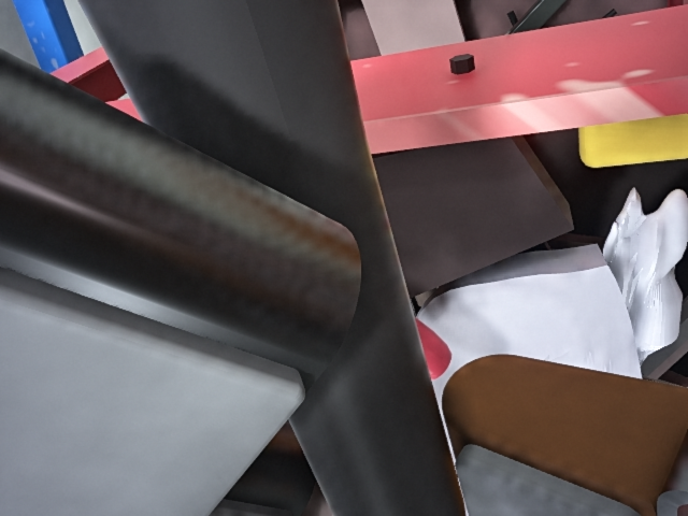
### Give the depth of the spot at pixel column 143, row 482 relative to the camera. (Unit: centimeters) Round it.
5 centimeters

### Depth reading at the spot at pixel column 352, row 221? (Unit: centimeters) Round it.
7 centimeters

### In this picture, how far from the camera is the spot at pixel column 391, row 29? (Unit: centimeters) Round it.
42 centimeters

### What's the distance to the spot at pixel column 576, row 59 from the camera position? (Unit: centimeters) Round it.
18 centimeters

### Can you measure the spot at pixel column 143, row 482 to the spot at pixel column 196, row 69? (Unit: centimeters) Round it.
3 centimeters

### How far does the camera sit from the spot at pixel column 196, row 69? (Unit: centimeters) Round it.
6 centimeters

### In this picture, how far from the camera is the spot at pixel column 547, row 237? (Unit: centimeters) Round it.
19 centimeters

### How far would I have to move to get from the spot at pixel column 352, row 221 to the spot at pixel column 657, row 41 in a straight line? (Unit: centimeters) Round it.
15 centimeters

